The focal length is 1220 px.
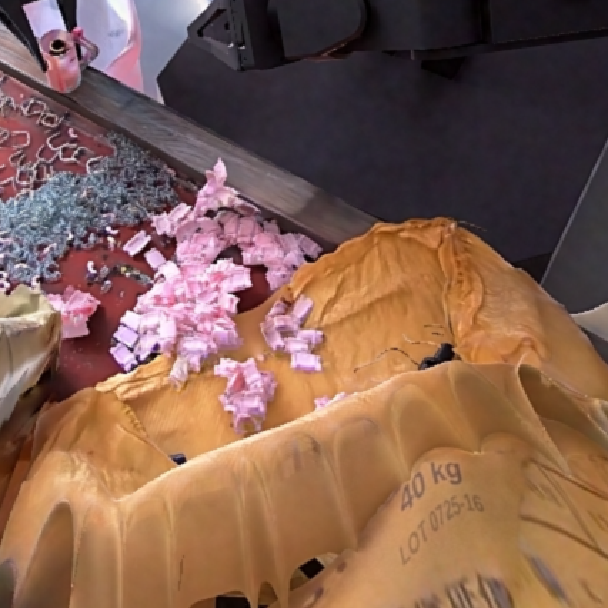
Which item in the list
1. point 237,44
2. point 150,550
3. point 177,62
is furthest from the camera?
point 177,62

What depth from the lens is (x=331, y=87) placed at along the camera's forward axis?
172.7 centimetres

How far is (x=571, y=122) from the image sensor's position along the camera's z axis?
1.718m

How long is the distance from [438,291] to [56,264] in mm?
329

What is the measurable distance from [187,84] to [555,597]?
1105 mm

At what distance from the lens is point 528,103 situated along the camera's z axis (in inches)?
68.12

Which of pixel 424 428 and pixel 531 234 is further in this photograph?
pixel 531 234

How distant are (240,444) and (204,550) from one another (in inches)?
2.81

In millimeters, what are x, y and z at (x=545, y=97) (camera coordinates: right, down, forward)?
(344, -294, 1737)

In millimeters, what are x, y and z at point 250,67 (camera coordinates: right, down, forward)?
(-41, -180, 919)

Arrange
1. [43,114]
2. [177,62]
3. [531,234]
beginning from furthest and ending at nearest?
[177,62] → [531,234] → [43,114]

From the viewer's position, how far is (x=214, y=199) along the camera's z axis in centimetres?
106.5

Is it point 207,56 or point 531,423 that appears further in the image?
point 207,56

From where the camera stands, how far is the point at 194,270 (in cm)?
104.3

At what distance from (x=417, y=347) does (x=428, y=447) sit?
0.674 feet

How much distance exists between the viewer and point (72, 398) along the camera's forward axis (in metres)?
0.923

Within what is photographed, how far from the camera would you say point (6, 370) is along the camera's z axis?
0.900 metres

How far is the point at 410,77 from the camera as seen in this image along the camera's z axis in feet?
5.718

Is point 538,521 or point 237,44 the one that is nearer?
point 538,521

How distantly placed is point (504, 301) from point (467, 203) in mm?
668

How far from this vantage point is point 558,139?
1.702m

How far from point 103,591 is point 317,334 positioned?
307 millimetres

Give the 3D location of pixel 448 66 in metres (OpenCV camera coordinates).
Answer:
(0.206, -0.337, 1.723)
